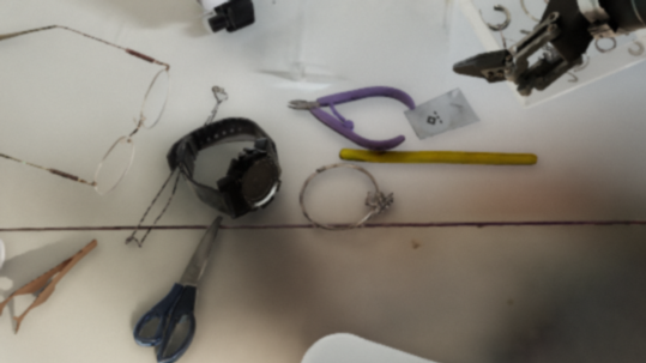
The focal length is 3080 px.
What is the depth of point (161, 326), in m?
2.443
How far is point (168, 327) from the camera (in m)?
2.442
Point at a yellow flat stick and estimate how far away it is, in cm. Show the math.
Location: (506, 157)
Edges: (339, 155), (536, 159)
Apparent size = sqrt((536 - 339)^2 + (159 - 155)^2) = 197 px
True size: about 16.2 cm
Distance = focal length * true size / apparent size = 3080 * 16.2 / 197 = 253.3 cm
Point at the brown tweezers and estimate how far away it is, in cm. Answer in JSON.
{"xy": [38, 282], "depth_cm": 246.8}
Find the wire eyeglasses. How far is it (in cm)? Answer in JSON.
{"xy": [157, 96], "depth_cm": 254.6}
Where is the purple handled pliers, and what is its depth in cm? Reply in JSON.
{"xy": [342, 98], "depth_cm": 256.1}
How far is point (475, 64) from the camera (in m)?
2.353
